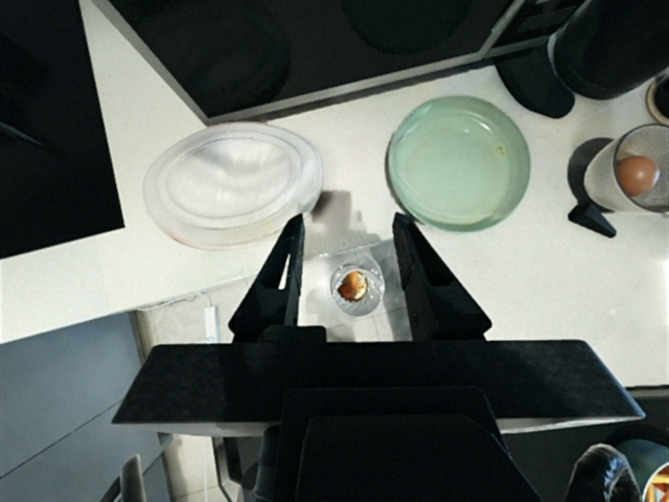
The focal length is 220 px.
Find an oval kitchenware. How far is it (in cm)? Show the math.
Position in the image: (262, 174)
Edges: (144, 203), (322, 168)
Apparent span = sqrt((322 - 144)^2 + (203 - 168)^2) = 181 px
Real span ≈ 23.6 cm
Depth = focal length * real span / apparent span = 220 * 23.6 / 181 = 28.7 cm
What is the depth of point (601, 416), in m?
0.044
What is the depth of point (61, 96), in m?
0.333
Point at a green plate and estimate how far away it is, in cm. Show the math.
Position in the image: (482, 176)
Edges: (388, 164), (532, 164)
Apparent span = 532 - 388 = 144 px
Real span ≈ 20.1 cm
Depth = focal length * real span / apparent span = 220 * 20.1 / 144 = 30.7 cm
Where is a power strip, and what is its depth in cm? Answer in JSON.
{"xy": [210, 334], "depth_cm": 110.7}
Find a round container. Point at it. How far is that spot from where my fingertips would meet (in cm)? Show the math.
Where the fingertips would meet: at (350, 218), depth ≈ 12.4 cm
Round container: at (355, 310), depth ≈ 92.6 cm
Ahead = object depth - fingertip depth = 92.6 - 12.4 = 80.2 cm
Right of the fingertips ≈ 8.3 cm
Down from the fingertips ≈ 27.2 cm
Total distance = sqrt(ahead^2 + right^2 + down^2) = sqrt(80.2^2 + 8.3^2 + 27.2^2) = 85.1 cm
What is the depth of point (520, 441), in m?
0.306
